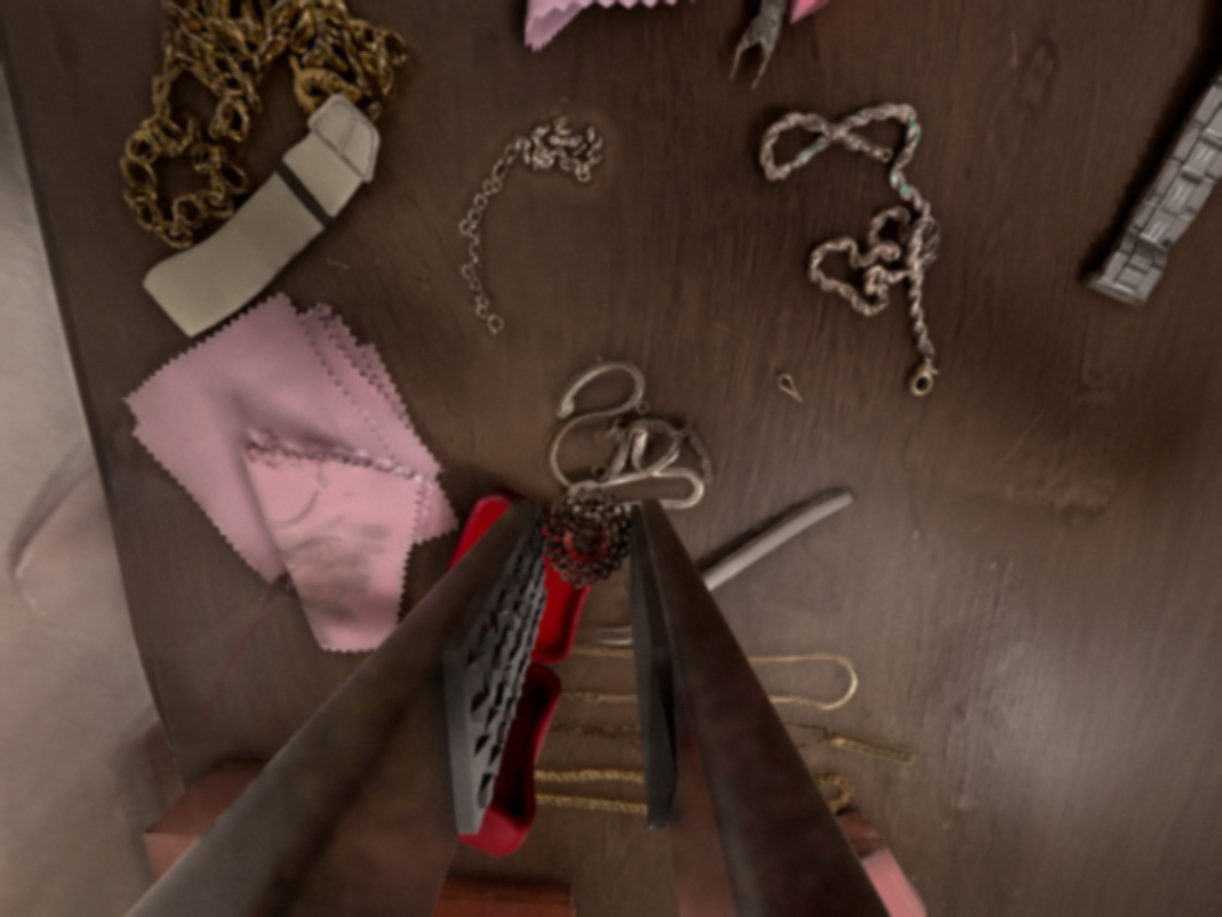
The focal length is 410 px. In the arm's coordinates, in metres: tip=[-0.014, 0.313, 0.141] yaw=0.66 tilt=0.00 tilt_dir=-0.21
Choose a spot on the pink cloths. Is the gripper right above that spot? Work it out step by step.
Pink cloths: at (203, 394)
Going straight down, the gripper lands at: (596, 484)
Error right in the picture ≈ -0.144 m
Error up in the picture ≈ 0.033 m
Picture right, in the arm's axes = (cos(yaw), sin(yaw)) = (cos(0.66), sin(0.66)) = (0.790, 0.613)
Picture up, in the arm's axes = (-sin(yaw), cos(yaw)) = (-0.613, 0.790)
Move = error right × picture right + error up × picture up = -0.144 × (0.790, 0.613) + 0.033 × (-0.613, 0.790) = (-0.134, -0.062) m
Goal = tip + move = (-0.014, 0.313) + (-0.134, -0.062) = (-0.148, 0.251) m
Distance to move = √((-0.134)² + (-0.062)²) = 0.148 m
Lined up (within 0.02 m)? 0.148 ≥ 0.02, so no
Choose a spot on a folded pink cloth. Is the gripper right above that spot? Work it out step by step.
Folded pink cloth: at (302, 499)
Going straight down, the gripper lands at: (596, 484)
Error right in the picture ≈ -0.107 m
Error up in the picture ≈ -0.004 m
Picture right, in the arm's axes = (cos(yaw), sin(yaw)) = (cos(0.66), sin(0.66)) = (0.790, 0.613)
Picture up, in the arm's axes = (-sin(yaw), cos(yaw)) = (-0.613, 0.790)
Move = error right × picture right + error up × picture up = -0.107 × (0.790, 0.613) + (-0.004) × (-0.613, 0.790) = (-0.082, -0.069) m
Goal = tip + move = (-0.014, 0.313) + (-0.082, -0.069) = (-0.096, 0.244) m
Distance to move = √((-0.082)² + (-0.069)²) = 0.107 m
Lined up (within 0.02 m)? 0.107 ≥ 0.02, so no
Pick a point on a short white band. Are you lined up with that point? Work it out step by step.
Short white band: at (350, 148)
Going straight down, the gripper lands at: (596, 484)
Error right in the picture ≈ -0.076 m
Error up in the picture ≈ 0.109 m
Picture right, in the arm's axes = (cos(yaw), sin(yaw)) = (cos(0.66), sin(0.66)) = (0.790, 0.613)
Picture up, in the arm's axes = (-sin(yaw), cos(yaw)) = (-0.613, 0.790)
Move = error right × picture right + error up × picture up = -0.076 × (0.790, 0.613) + 0.109 × (-0.613, 0.790) = (-0.127, 0.040) m
Goal = tip + move = (-0.014, 0.313) + (-0.127, 0.040) = (-0.141, 0.353) m
Distance to move = √((-0.127)² + 0.040²) = 0.133 m
Lined up (within 0.02 m)? 0.133 ≥ 0.02, so no
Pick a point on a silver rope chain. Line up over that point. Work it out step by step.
Silver rope chain: at (917, 266)
Going straight down, the gripper lands at: (596, 484)
Error right in the picture ≈ 0.108 m
Error up in the picture ≈ 0.074 m
Picture right, in the arm's axes = (cos(yaw), sin(yaw)) = (cos(0.66), sin(0.66)) = (0.790, 0.613)
Picture up, in the arm's axes = (-sin(yaw), cos(yaw)) = (-0.613, 0.790)
Move = error right × picture right + error up × picture up = 0.108 × (0.790, 0.613) + 0.074 × (-0.613, 0.790) = (0.040, 0.125) m
Goal = tip + move = (-0.014, 0.313) + (0.040, 0.125) = (0.026, 0.438) m
Distance to move = √(0.040² + 0.125²) = 0.131 m
Lined up to begin with (within 0.02 m)? 0.131 ≥ 0.02, so no
